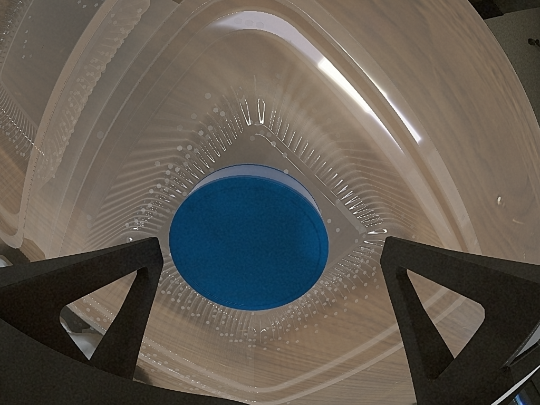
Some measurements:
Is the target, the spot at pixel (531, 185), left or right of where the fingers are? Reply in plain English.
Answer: Pretty sure it's right.
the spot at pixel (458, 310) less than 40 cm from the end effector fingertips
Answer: yes
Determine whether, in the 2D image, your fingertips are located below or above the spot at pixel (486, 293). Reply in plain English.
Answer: The fingertips appear above the spot at pixel (486, 293) in the 2D image.
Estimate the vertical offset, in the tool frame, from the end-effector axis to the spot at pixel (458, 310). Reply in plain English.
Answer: In the tool frame, the vertical correction needed to align with the spot at pixel (458, 310) is 7.5 cm down.
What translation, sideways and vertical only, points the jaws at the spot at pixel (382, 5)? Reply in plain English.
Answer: 4.4 cm to the right and 10.5 cm up should do it.
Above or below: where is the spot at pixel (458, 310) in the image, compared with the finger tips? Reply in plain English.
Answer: In the image, the spot at pixel (458, 310) is below the finger tips.
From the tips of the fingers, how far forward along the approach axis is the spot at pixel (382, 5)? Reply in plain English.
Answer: 0.9 cm from the fingertips.
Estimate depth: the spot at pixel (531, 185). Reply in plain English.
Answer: About 9.5 cm from the camera.
